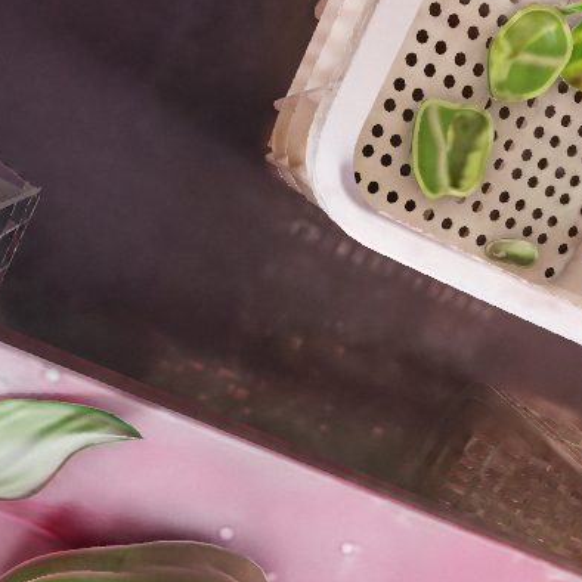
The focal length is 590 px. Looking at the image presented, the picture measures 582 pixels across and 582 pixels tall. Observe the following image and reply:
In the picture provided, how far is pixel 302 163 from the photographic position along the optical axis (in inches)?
14.12

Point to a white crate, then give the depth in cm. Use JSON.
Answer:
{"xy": [341, 61], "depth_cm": 27.3}

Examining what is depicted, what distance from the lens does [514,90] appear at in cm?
52.8

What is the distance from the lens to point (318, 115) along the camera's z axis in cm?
27.8

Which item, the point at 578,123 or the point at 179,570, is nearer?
the point at 179,570

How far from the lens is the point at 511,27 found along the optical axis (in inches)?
20.19

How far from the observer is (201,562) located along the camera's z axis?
0.629ft

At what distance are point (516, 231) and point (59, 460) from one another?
19.60 inches

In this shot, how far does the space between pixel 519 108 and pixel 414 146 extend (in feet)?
0.372

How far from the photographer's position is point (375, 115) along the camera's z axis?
1.719ft

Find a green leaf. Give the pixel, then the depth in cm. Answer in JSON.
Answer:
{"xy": [18, 439], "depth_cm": 18.2}

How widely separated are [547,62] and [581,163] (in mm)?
102

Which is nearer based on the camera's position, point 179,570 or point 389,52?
point 179,570

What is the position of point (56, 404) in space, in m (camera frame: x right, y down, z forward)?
(-0.073, 0.036, 0.183)

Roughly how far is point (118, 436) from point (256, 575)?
0.072 meters

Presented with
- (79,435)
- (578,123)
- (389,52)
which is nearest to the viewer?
(79,435)

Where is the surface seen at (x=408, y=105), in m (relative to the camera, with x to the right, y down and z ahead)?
(0.103, -0.162, 0.526)

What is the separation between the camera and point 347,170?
25.4 cm

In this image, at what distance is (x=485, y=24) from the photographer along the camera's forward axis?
1.698 feet
